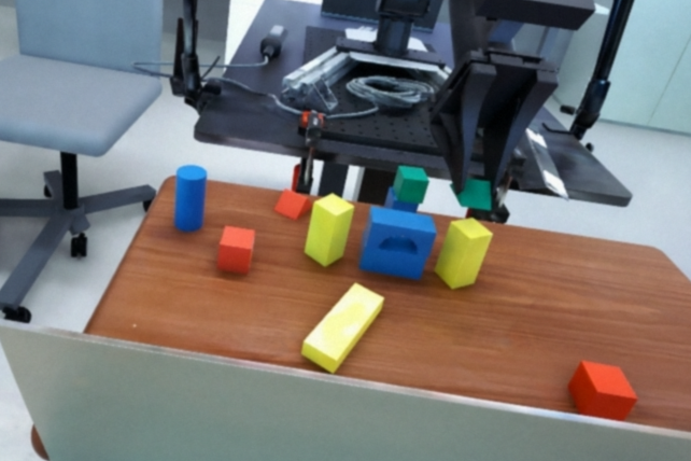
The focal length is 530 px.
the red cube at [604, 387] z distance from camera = 38 cm.
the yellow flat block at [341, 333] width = 3 cm.
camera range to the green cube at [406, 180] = 57 cm.
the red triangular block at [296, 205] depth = 58 cm.
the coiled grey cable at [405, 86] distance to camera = 92 cm.
